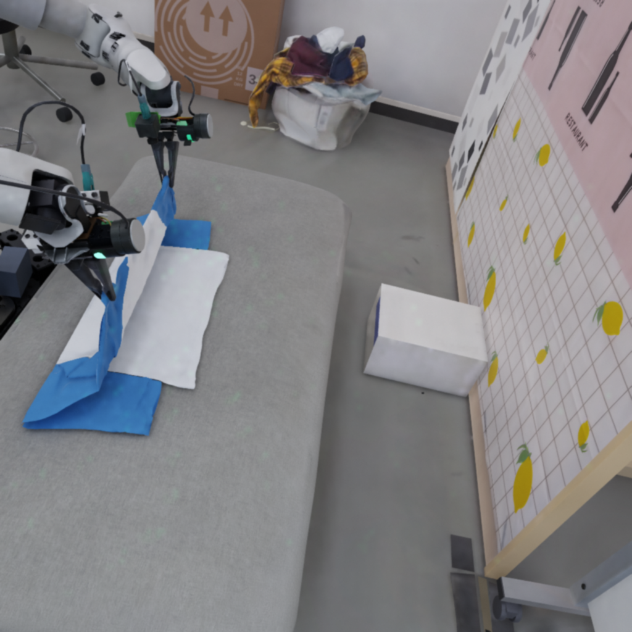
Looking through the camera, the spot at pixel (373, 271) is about 1.77 meters away.
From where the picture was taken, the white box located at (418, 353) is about 1.37 meters away.
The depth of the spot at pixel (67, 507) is 0.69 meters.
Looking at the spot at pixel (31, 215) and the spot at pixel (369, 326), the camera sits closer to the spot at pixel (31, 215).
